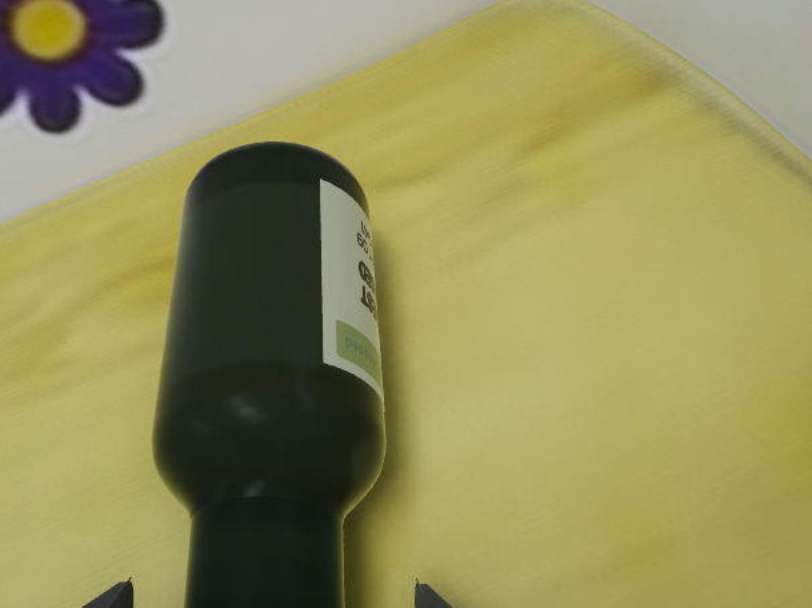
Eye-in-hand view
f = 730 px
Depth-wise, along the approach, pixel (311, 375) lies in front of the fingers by 7 mm.
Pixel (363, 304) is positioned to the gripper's right.
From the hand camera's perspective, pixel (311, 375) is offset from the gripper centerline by 38 mm up.
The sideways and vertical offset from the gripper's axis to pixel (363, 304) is 18 mm right and 48 mm up.
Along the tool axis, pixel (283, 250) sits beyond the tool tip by 27 mm.
